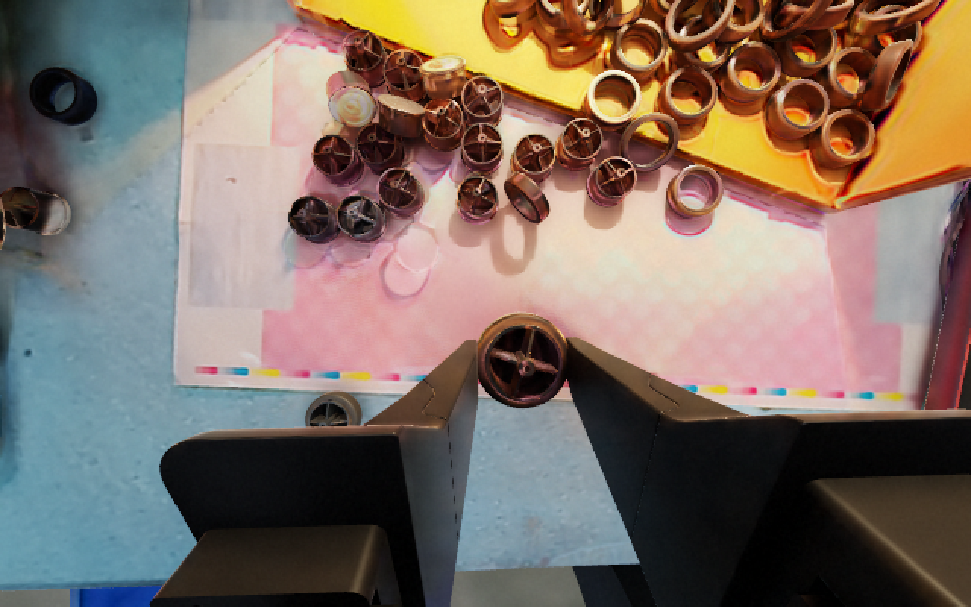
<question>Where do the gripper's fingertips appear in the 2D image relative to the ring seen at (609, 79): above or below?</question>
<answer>below</answer>
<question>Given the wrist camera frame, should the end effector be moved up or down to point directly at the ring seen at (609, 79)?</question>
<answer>up</answer>
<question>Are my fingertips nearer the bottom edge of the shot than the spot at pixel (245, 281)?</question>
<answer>yes</answer>
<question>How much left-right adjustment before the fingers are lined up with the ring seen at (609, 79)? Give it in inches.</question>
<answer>right: 2.7 inches</answer>
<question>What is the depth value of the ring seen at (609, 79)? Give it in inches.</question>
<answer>about 7.3 inches</answer>
